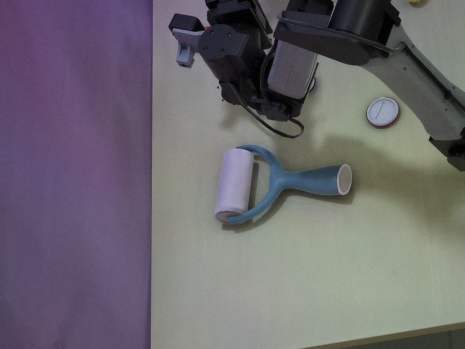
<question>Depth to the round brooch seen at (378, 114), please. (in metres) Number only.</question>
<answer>2.34</answer>
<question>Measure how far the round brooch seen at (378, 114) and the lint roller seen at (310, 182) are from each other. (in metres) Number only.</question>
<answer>0.15</answer>
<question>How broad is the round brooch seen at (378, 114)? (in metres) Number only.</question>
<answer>0.05</answer>
